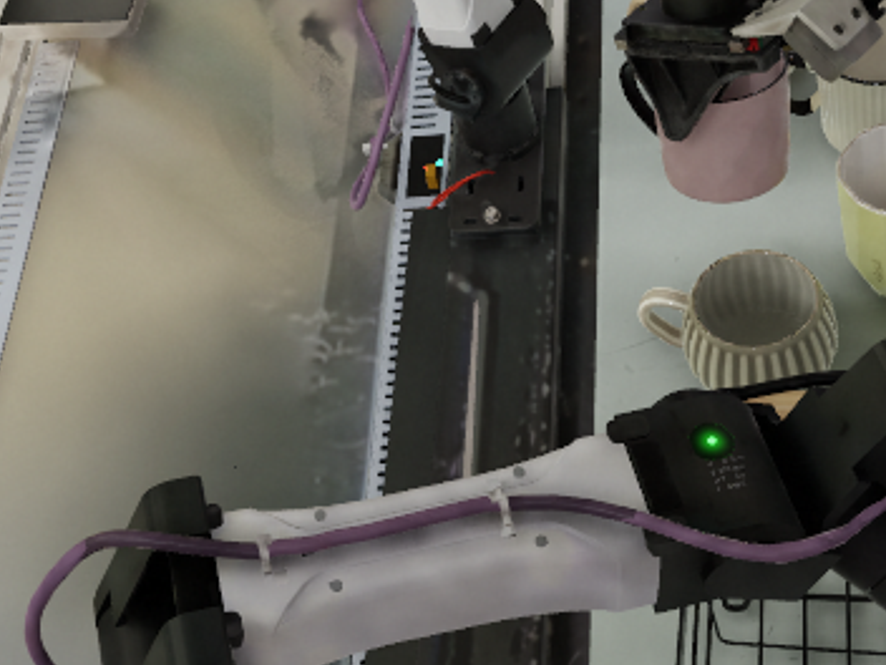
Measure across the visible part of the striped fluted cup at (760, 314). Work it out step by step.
Real size ≈ 12.6 cm
Edges: (657, 334), (830, 301)
Size in the image = √((830 − 657)² + (334 − 301)²) = 176 px
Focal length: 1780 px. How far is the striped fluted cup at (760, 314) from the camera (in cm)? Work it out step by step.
Depth = focal length × real size / size in the image = 1780 × 12.6 / 176 = 127.4 cm
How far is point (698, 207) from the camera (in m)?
1.360
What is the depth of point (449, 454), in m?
1.277
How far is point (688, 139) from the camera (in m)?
1.165
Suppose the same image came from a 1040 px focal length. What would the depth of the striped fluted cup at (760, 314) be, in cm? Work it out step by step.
Depth = focal length × real size / size in the image = 1040 × 12.6 / 176 = 74.5 cm
